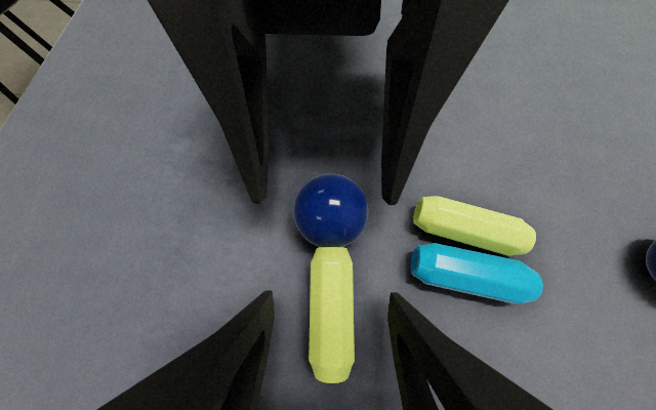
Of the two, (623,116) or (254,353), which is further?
(623,116)

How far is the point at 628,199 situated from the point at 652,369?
82 millimetres

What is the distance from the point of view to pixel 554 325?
116 millimetres

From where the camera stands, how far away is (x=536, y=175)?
5.55 inches

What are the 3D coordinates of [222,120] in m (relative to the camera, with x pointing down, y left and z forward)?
(-0.027, 0.034, 0.082)

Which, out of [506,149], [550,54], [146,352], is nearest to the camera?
[146,352]

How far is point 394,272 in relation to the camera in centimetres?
12.5

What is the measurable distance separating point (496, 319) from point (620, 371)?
0.174 feet

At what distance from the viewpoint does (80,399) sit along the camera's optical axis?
0.109 metres

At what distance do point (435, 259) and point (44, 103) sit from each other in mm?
251

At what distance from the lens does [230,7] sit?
7.5 centimetres

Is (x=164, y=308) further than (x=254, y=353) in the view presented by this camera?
Yes

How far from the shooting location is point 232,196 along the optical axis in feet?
0.457

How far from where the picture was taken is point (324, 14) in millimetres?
103

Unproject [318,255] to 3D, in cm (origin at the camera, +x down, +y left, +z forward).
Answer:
(2.2, 0.4, 10.8)

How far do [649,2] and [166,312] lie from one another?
377 millimetres

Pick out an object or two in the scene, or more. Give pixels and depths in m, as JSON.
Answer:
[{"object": "dark blue ball", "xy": [330, 197], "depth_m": 0.101}, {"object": "yellow stick", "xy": [327, 279], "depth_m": 0.102}, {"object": "light blue stick", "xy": [501, 273], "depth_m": 0.105}]

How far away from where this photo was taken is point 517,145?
0.147 meters
